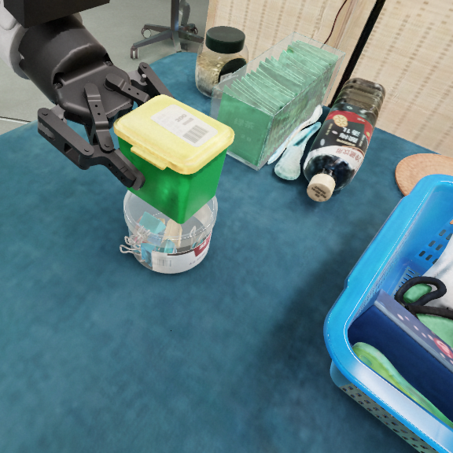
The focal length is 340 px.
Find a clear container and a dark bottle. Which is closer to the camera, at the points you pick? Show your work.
Clear container: at (183, 255), depth ≈ 36.0 cm
Dark bottle: at (341, 159), depth ≈ 43.5 cm
Compare the depths: 36.0 < 43.5
Answer: clear container
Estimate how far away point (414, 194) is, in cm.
33.6
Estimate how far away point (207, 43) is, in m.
0.575
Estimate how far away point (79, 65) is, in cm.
31.9
